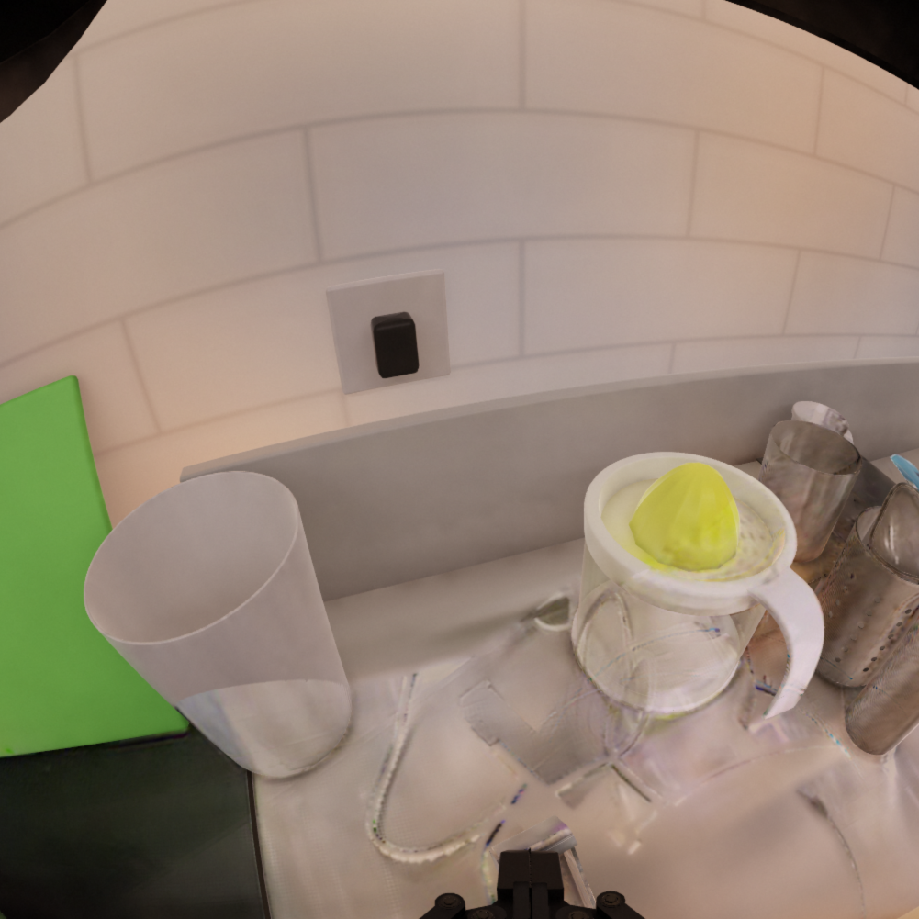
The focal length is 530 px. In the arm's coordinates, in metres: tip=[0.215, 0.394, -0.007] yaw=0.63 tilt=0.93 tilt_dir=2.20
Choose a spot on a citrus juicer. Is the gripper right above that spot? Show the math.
Citrus juicer: pixel (639, 523)
Going straight down, the gripper lands at: (528, 867)
Error right in the picture: about 0.079 m
Error up in the picture: about 0.233 m
Picture right, in the arm's axes = (cos(yaw), sin(yaw)) = (cos(0.63), sin(0.63)) = (0.808, 0.589)
Picture up, in the arm's axes = (-sin(yaw), cos(yaw)) = (-0.589, 0.808)
Move = error right * picture right + error up * picture up = 0.079 * (0.808, 0.589) + 0.233 * (-0.589, 0.808) = (-0.073, 0.235) m
New position = tip + move = (0.215, 0.394) + (-0.073, 0.235) = (0.142, 0.629) m
Length of the move = sqrt((-0.073)^2 + 0.235^2) = 0.246 m
Lined up (within 0.02 m)? 0.246 >= 0.02, so no
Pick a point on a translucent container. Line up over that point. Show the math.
Translucent container: pixel (215, 557)
Going straight down, the gripper lands at: (528, 867)
Error right in the picture: about -0.234 m
Error up in the picture: about 0.212 m
Picture right, in the arm's axes = (cos(yaw), sin(yaw)) = (cos(0.63), sin(0.63)) = (0.808, 0.589)
Picture up, in the arm's axes = (-sin(yaw), cos(yaw)) = (-0.589, 0.808)
Move = error right * picture right + error up * picture up = -0.234 * (0.808, 0.589) + 0.212 * (-0.589, 0.808) = (-0.314, 0.033) m
New position = tip + move = (0.215, 0.394) + (-0.314, 0.033) = (-0.099, 0.427) m
Length of the move = sqrt((-0.314)^2 + 0.033^2) = 0.316 m
Lined up before moving (within 0.02 m)? 0.316 >= 0.02, so no
